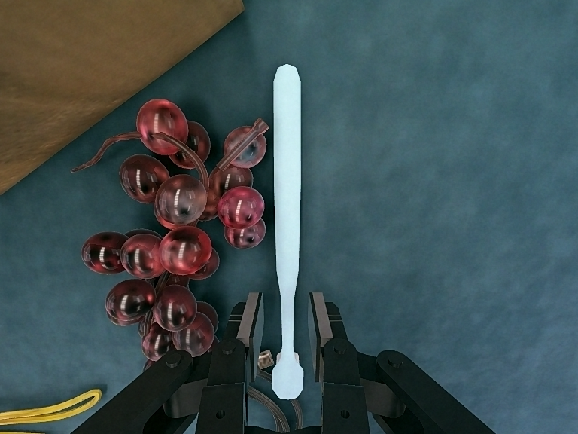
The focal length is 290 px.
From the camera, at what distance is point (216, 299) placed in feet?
0.58

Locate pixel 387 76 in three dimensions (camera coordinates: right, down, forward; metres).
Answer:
(0.048, -0.069, 0.143)

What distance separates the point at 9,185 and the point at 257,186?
12.9 centimetres

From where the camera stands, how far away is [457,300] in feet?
0.59

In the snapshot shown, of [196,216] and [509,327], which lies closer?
[196,216]

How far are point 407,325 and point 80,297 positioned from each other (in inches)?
7.97

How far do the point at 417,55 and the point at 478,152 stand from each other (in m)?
0.06

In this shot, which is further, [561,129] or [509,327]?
[509,327]

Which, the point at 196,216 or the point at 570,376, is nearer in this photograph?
the point at 196,216

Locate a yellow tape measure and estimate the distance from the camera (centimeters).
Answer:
[18,415], 18.4 centimeters

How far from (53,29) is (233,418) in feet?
0.37

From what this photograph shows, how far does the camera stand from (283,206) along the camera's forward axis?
0.15 metres

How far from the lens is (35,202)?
0.16m

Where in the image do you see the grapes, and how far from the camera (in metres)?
(184, 141), 0.126 metres

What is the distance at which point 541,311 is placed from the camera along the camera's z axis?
183mm

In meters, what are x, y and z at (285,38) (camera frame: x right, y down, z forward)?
(-0.002, -0.084, 0.138)

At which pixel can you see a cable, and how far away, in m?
(268, 404), 0.194 m

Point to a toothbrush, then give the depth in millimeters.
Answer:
[291, 130], 143 millimeters

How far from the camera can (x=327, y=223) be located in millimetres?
165

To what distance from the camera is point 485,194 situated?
0.16 m

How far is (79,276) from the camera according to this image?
0.17m
